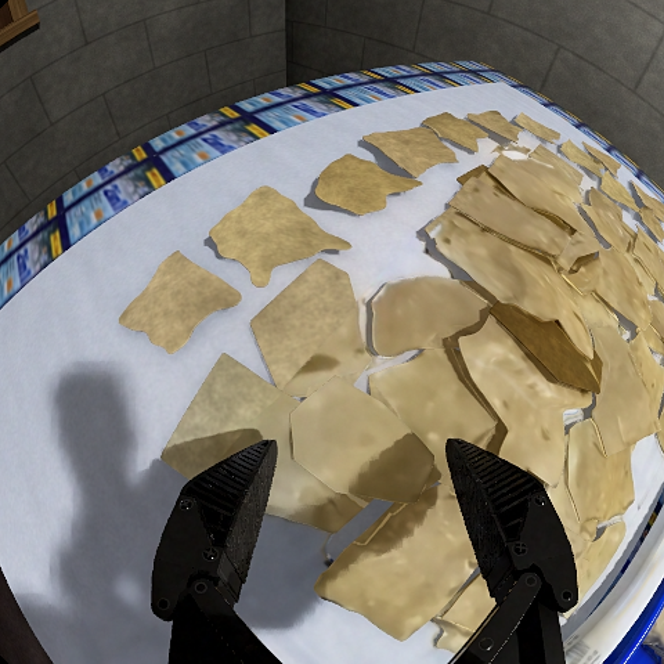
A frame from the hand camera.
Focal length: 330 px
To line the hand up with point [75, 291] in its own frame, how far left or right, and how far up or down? left by 23.6 centimeters, then up by 6.3 centimeters
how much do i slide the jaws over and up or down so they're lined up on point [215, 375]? left by 8.7 centimeters, then up by 1.4 centimeters
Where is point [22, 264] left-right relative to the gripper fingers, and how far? left by 34.5 centimeters
